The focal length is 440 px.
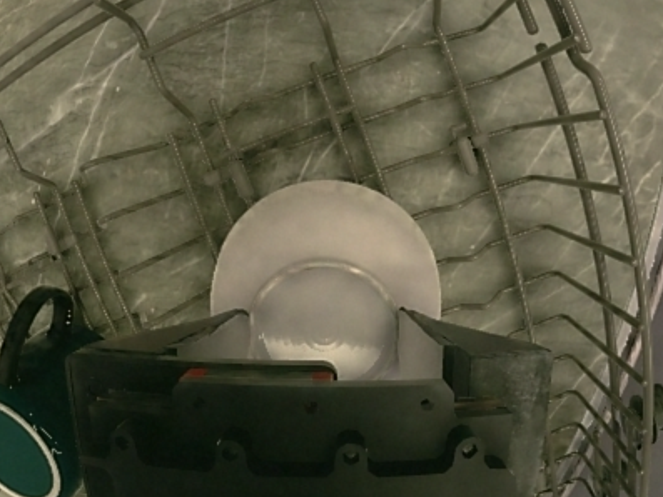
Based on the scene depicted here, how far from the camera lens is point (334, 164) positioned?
0.24m

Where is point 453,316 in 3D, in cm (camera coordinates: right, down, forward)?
(7.2, 4.0, 25.4)

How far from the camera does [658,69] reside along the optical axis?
21.8cm

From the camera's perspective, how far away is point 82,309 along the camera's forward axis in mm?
247

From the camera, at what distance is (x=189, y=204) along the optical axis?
24.5cm

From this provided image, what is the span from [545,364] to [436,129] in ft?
0.56

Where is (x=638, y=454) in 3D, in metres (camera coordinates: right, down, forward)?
(0.242, 0.161, 0.262)

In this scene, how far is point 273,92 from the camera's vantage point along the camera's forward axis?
0.758ft

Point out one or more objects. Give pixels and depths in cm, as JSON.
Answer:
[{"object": "wire dish rack", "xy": [650, 409], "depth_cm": 15.5}]

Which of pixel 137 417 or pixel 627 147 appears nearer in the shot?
pixel 137 417

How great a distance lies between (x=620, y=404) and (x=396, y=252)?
14.5 centimetres

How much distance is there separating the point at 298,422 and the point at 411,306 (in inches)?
4.14

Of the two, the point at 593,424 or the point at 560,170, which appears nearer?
the point at 560,170

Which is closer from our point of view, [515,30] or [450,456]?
[450,456]

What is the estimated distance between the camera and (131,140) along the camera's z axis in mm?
238

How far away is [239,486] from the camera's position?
0.07 metres

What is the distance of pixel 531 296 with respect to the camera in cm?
25.0

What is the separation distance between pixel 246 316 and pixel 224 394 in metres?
0.09
